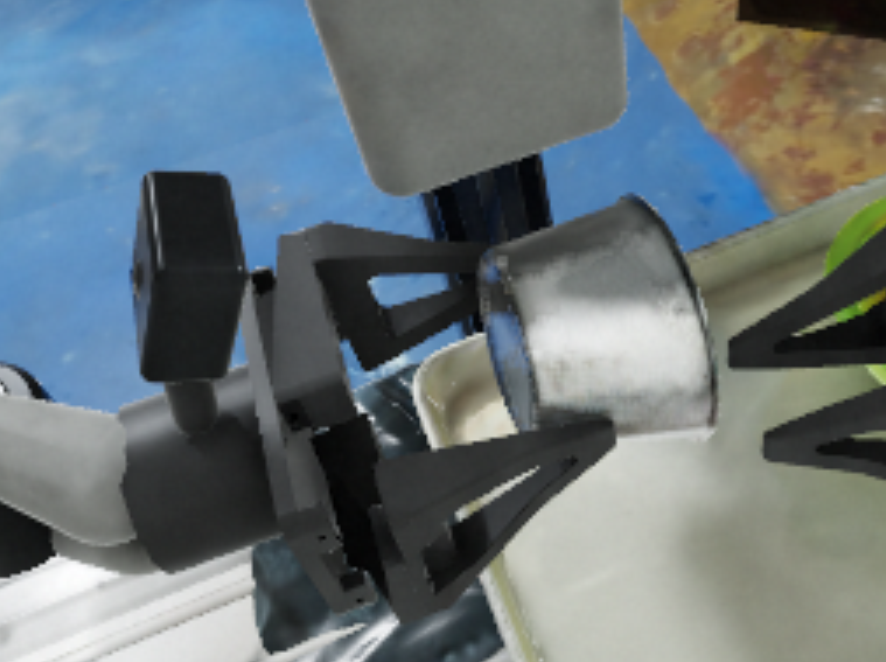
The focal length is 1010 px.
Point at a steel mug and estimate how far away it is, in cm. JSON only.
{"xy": [551, 327], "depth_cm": 30.7}
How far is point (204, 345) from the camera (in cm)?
25.9
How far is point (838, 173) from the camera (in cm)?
172.6
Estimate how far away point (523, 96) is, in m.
0.584
